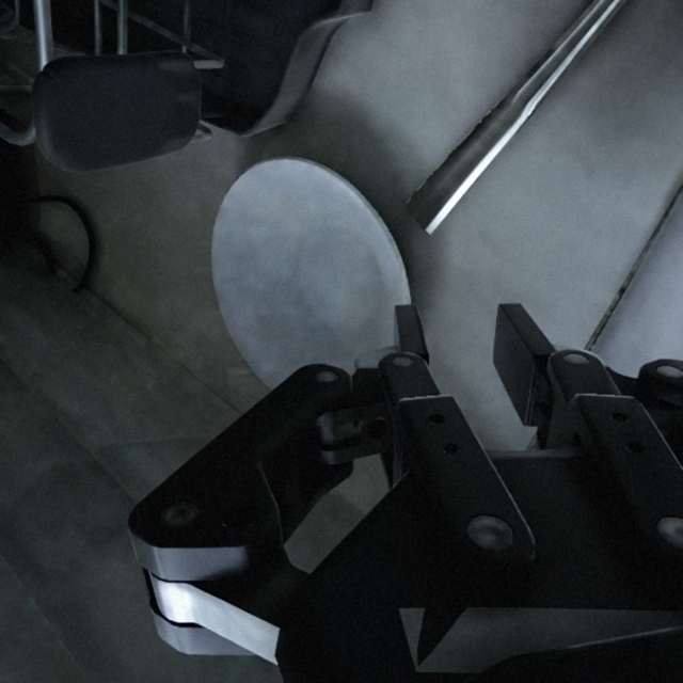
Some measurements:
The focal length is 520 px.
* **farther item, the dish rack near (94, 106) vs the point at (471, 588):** The dish rack near (94, 106).
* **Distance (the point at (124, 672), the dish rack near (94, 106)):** 278mm.
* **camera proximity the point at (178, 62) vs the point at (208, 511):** The point at (208, 511).
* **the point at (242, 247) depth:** 305mm.
